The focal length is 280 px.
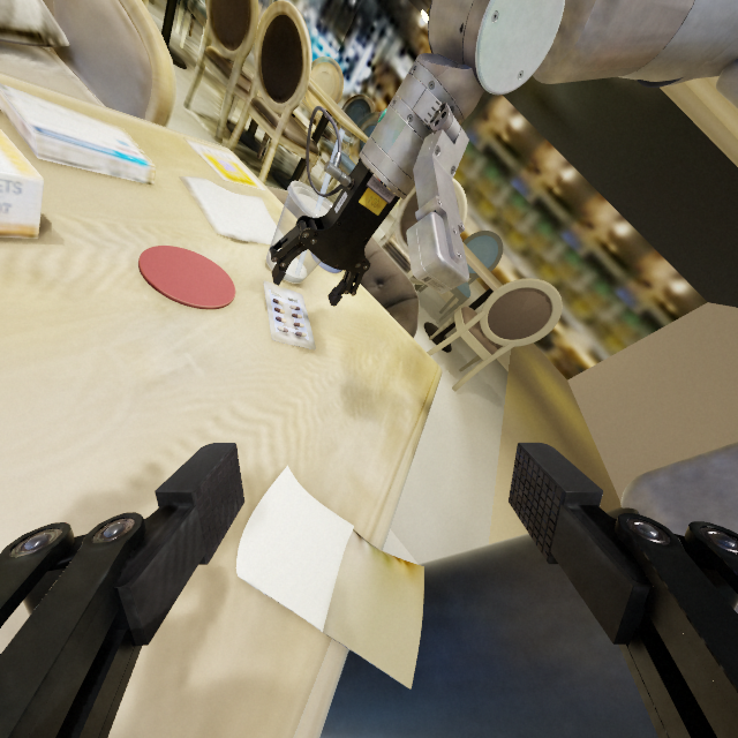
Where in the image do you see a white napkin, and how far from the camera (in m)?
(209, 197), 0.404 m

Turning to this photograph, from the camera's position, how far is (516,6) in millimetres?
171

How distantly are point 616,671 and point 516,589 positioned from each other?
69mm

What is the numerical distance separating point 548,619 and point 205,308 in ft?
1.296

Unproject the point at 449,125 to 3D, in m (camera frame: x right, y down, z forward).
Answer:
(0.058, -0.176, 0.202)

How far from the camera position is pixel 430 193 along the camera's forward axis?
0.199 m

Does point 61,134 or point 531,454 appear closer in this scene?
point 531,454

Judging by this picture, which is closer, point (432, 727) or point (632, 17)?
point (632, 17)

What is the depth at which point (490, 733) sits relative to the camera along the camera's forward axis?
214 mm

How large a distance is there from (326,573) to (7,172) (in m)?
0.350

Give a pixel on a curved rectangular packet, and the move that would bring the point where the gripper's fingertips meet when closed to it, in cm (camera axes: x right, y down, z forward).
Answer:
(317, 563), offset (-4.0, 11.6, 13.6)

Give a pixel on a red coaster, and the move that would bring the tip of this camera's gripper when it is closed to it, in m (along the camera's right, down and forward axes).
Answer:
(173,263), offset (-0.205, -0.137, 0.220)

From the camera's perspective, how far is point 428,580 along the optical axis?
312 millimetres

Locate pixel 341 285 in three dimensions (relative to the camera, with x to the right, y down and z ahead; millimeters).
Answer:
(-34, -106, 354)

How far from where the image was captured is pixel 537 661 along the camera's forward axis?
7.89 inches

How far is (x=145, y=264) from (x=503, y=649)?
45.3cm

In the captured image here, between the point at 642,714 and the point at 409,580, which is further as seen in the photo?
the point at 409,580

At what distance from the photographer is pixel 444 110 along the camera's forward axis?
0.202m

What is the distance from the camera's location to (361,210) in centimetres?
27.4

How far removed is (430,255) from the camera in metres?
0.180
